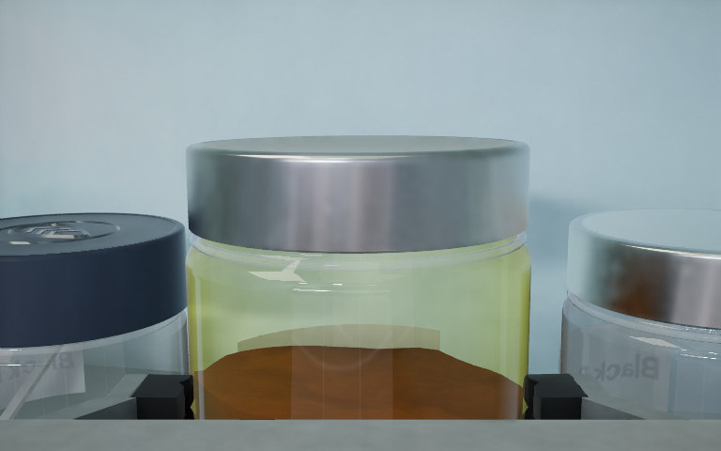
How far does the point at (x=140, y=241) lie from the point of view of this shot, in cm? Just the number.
25

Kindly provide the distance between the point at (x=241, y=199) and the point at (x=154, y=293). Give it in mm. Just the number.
110

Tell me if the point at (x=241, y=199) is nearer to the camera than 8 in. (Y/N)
Y

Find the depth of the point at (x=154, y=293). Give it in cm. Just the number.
25

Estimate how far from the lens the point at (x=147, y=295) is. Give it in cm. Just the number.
25

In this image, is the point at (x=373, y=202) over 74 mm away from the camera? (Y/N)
Y

